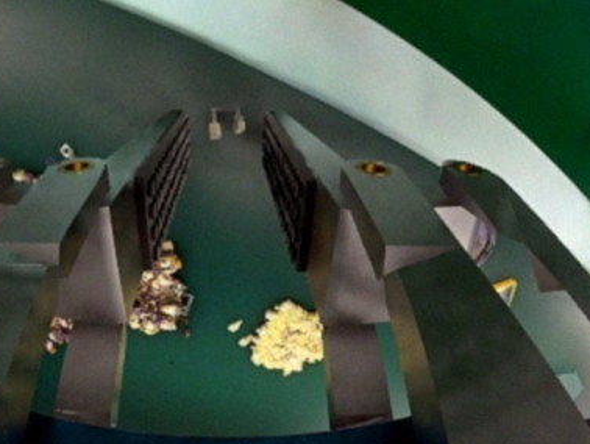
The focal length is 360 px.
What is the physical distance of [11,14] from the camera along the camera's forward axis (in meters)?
0.099

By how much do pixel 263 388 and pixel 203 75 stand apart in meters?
0.185

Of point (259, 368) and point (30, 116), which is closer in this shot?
point (30, 116)

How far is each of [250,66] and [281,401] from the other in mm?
203

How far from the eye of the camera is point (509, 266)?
21.0cm

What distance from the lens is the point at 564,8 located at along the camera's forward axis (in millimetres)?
164

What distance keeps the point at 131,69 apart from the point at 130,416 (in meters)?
0.228

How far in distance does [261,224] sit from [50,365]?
17.0cm

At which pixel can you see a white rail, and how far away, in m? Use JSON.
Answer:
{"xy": [266, 17], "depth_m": 0.124}

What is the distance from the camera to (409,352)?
2.4 cm

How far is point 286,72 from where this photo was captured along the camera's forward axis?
13.5 cm

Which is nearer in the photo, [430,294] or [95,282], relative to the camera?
[430,294]

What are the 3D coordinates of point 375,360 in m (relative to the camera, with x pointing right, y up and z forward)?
(0.013, -0.022, 0.055)

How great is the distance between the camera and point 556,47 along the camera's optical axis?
0.570 ft

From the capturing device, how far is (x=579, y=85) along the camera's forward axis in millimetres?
189

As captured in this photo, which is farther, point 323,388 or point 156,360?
point 323,388

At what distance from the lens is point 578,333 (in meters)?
0.287

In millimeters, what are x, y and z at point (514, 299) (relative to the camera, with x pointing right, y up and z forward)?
(160, -61, 227)
